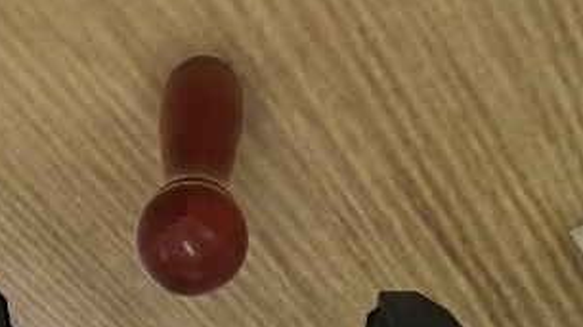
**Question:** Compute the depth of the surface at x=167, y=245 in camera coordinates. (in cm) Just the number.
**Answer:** 11.3

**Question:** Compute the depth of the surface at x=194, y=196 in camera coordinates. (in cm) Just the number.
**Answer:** 11.6

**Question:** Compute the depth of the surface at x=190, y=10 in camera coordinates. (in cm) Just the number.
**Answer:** 16.9

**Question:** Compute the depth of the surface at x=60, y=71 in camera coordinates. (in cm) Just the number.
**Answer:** 17.3

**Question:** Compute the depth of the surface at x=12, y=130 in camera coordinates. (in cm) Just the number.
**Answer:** 17.9

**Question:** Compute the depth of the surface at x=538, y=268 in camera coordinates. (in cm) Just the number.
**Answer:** 20.8

